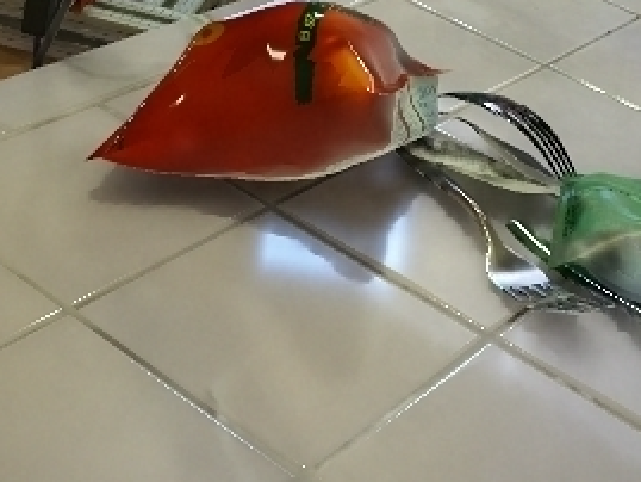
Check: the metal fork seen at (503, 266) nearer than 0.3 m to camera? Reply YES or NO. NO
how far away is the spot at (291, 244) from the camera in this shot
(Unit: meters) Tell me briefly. Depth: 0.549 m.
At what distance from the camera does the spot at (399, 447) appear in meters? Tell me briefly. Looks like 0.459 m.
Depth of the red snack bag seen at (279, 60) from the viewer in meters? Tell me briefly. Looks like 0.527 m.
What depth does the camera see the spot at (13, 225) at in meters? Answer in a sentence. It's roughly 0.530 m from the lens.
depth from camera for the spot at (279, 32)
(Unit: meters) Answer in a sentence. I'd estimate 0.530 m.
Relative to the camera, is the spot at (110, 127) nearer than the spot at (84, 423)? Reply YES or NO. NO
